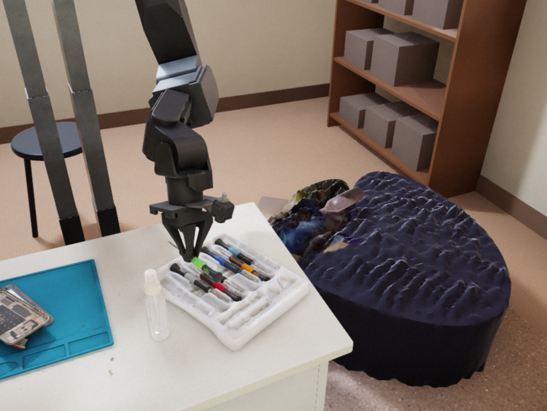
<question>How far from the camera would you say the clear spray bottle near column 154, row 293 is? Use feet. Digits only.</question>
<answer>2.5</answer>
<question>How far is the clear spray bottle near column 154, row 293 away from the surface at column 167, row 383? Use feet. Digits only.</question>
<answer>0.4</answer>
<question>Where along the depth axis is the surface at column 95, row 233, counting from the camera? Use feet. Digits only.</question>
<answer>7.5</answer>
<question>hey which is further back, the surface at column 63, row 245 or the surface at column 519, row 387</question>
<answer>surface at column 63, row 245</answer>
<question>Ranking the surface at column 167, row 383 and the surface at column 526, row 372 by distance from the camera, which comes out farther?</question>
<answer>surface at column 526, row 372</answer>
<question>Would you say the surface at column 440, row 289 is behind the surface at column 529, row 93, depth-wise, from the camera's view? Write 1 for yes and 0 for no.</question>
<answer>0</answer>
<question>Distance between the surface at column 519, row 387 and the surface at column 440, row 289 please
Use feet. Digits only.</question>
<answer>1.5</answer>
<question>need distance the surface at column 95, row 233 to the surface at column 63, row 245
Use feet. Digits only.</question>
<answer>0.5</answer>
